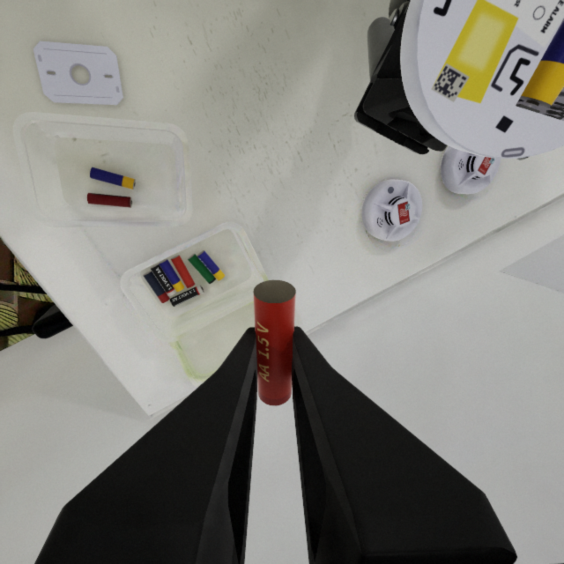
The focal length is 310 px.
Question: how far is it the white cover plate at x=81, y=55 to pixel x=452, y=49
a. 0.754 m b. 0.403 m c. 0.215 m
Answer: b. 0.403 m

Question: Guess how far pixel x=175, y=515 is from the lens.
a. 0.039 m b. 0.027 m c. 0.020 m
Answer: a. 0.039 m

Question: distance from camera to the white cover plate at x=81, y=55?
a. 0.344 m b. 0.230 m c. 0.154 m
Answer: a. 0.344 m

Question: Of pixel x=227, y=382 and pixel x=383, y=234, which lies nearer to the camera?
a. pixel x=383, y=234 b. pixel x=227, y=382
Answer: b. pixel x=227, y=382

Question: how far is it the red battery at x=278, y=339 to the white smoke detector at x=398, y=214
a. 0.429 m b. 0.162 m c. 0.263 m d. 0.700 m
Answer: a. 0.429 m

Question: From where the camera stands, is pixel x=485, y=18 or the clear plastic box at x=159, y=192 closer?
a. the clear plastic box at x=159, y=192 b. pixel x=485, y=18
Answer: b. pixel x=485, y=18

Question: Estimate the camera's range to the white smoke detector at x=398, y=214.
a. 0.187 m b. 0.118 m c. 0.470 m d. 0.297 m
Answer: c. 0.470 m

